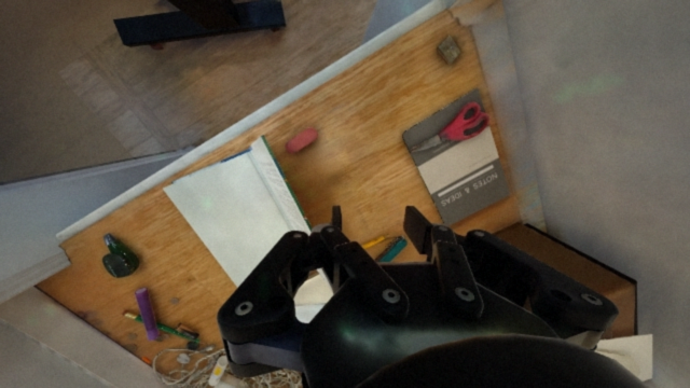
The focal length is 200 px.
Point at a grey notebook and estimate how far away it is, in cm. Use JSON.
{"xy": [460, 186], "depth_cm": 36.9}
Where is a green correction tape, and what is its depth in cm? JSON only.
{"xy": [120, 259], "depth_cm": 36.2}
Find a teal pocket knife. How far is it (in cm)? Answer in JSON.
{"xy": [390, 250], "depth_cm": 39.7}
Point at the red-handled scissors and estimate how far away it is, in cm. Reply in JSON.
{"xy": [454, 125], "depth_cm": 32.1}
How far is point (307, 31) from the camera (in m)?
0.89
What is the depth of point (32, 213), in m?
0.36
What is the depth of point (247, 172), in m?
0.32
